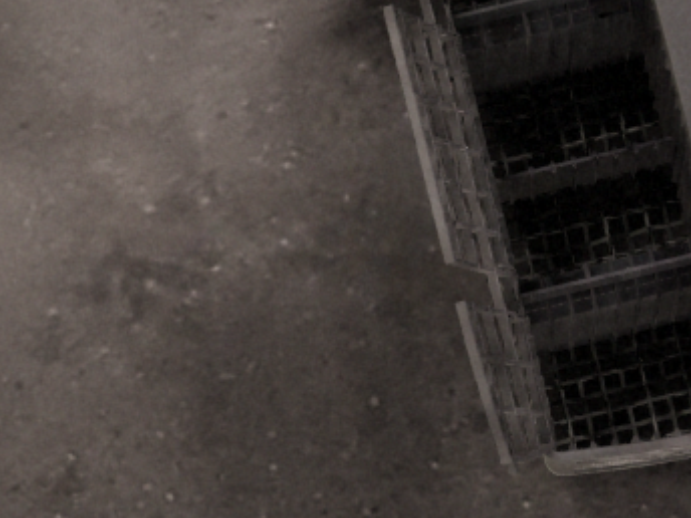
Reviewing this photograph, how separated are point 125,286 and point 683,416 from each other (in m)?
0.213

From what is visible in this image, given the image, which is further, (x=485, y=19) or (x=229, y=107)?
(x=229, y=107)

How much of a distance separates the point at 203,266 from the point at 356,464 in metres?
0.094

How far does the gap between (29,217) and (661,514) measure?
0.260 meters

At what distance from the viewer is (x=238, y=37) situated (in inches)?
52.38

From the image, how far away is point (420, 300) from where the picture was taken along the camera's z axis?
1312 mm

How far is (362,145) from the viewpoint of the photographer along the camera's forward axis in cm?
132.2

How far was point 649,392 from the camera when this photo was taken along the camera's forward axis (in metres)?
1.302

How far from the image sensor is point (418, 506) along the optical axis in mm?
1301

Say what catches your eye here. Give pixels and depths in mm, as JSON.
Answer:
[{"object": "grey cutlery basket", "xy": [675, 9], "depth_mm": 1100}]

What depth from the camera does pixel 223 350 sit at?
1314 millimetres

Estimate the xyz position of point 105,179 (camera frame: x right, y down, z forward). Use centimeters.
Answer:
(-9.0, -3.0, 132.6)

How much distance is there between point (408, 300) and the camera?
1.312 m

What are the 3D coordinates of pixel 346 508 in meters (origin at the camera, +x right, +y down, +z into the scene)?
(0.000, 0.092, 1.303)

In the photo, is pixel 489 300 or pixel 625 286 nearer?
pixel 625 286

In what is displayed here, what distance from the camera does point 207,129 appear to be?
1326 millimetres

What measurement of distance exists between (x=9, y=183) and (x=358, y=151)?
0.432ft
